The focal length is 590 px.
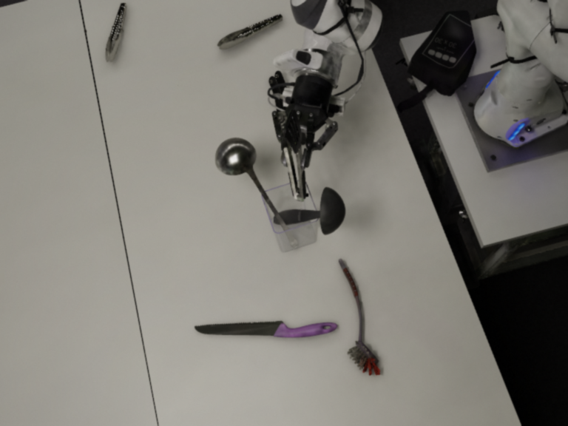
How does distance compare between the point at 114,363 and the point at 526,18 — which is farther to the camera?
the point at 114,363

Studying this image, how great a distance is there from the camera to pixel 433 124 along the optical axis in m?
1.514

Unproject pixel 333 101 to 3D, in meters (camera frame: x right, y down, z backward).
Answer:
(0.103, -0.229, -1.216)

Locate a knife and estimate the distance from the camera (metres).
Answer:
[282,327], 1.343 metres

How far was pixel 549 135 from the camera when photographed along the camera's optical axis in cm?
145.4

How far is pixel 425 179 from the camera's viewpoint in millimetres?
2145

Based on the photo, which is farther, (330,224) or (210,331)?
(210,331)

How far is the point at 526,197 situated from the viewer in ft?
4.656

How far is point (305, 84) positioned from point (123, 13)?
0.805 metres

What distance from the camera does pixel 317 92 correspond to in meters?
1.124

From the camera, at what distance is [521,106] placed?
1.322 meters

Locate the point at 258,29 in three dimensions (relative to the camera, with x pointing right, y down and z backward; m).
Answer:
(-0.070, -0.504, -1.628)

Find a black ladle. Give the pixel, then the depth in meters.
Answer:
[329,221], 1.151 meters

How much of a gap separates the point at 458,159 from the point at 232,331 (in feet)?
2.267

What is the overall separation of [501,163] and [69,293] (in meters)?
1.087

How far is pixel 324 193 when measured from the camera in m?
1.159

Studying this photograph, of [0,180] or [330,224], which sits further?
[0,180]

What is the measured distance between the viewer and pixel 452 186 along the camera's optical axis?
5.990 feet

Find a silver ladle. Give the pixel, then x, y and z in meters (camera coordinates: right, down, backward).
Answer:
(232, 156), at (-0.106, -0.117, -1.219)

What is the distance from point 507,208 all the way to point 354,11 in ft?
2.154
